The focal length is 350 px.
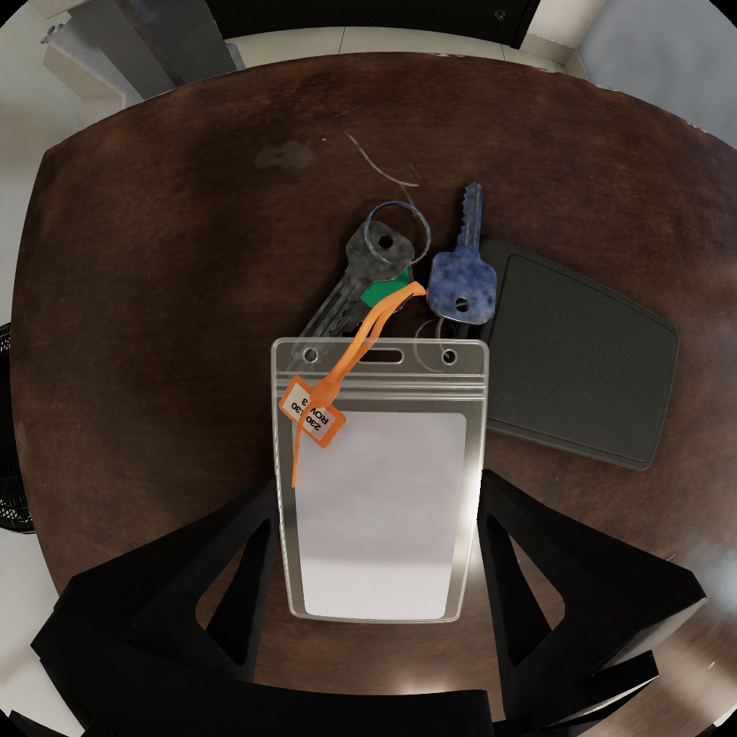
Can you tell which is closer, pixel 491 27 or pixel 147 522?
pixel 147 522

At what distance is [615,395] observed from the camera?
4.26 inches

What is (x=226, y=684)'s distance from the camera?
28 millimetres

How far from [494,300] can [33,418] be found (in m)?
0.223

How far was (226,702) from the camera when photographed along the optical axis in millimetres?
26

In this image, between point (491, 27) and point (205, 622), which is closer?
point (205, 622)

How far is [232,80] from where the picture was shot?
11.7 centimetres

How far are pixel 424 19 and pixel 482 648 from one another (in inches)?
61.43

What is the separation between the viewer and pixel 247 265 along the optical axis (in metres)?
0.117

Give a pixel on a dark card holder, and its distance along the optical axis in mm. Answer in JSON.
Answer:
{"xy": [576, 354], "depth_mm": 108}

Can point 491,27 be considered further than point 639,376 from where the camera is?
Yes

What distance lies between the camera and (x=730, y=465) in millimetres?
113

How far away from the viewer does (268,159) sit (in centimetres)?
11.7

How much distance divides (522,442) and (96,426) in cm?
17.6

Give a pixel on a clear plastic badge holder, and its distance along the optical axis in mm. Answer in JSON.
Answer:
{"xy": [346, 494], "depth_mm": 106}

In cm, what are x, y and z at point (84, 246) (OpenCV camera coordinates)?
(-13.5, -5.8, 11.8)

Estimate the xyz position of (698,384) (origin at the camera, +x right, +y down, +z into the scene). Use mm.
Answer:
(160, 8, 113)

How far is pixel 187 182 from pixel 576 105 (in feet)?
0.612

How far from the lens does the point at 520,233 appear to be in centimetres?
11.5
